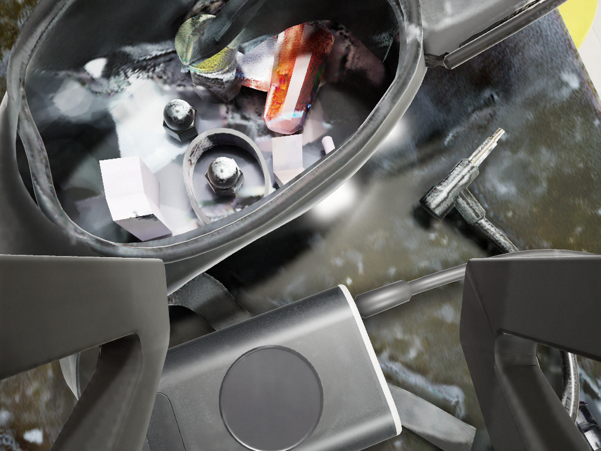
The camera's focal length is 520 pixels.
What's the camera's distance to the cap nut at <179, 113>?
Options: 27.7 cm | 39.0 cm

27.7 cm

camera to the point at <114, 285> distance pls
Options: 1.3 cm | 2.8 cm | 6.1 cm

6.1 cm

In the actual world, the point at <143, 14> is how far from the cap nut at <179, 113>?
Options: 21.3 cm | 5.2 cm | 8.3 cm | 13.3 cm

5.2 cm

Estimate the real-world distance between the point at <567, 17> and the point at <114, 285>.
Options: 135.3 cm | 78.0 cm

78.0 cm

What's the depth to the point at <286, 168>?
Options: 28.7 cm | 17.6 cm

28.7 cm

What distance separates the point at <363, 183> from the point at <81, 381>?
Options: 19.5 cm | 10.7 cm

19.5 cm

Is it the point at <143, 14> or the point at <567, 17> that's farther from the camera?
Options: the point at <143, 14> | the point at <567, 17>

the point at <567, 17>

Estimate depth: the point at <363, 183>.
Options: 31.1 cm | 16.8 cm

31.1 cm

